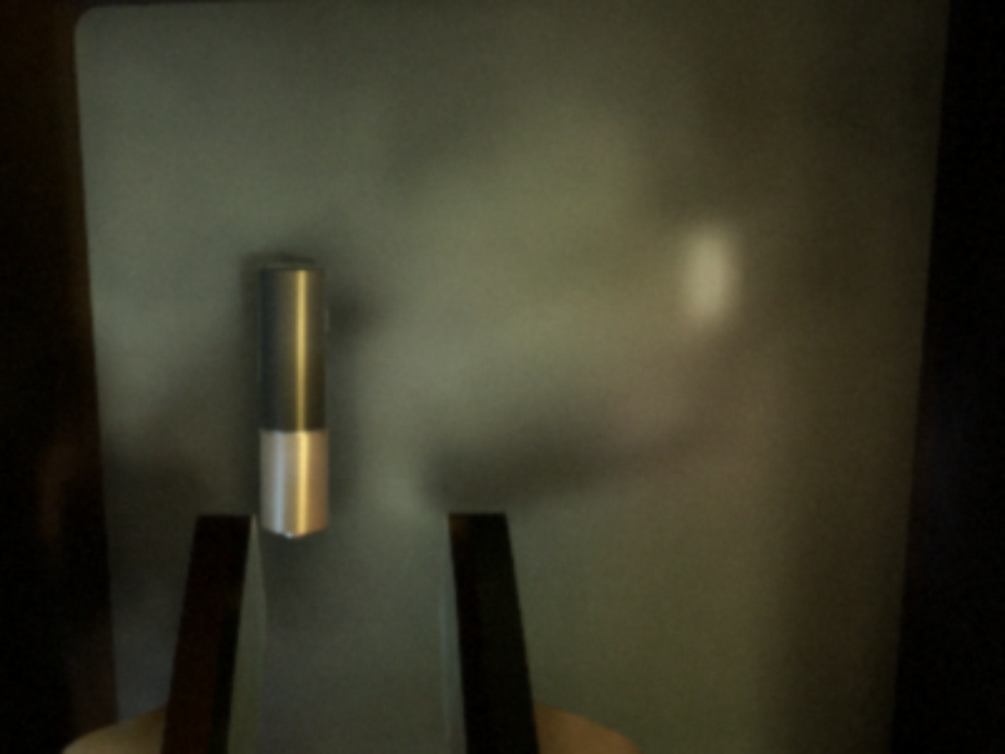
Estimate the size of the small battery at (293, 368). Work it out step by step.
True size ≈ 4.4 cm
Endpoints: (293, 263), (293, 536)
Size in the image = 536 - 263 = 273 px
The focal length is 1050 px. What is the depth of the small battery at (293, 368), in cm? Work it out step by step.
Depth = focal length · true size / size in the image = 1050 · 4.4 / 273 = 16.9 cm
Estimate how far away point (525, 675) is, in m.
0.106
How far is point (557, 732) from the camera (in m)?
0.105
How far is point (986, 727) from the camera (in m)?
0.157
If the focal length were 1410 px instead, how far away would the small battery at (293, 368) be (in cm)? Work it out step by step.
Depth = focal length · true size / size in the image = 1410 · 4.4 / 273 = 22.7 cm
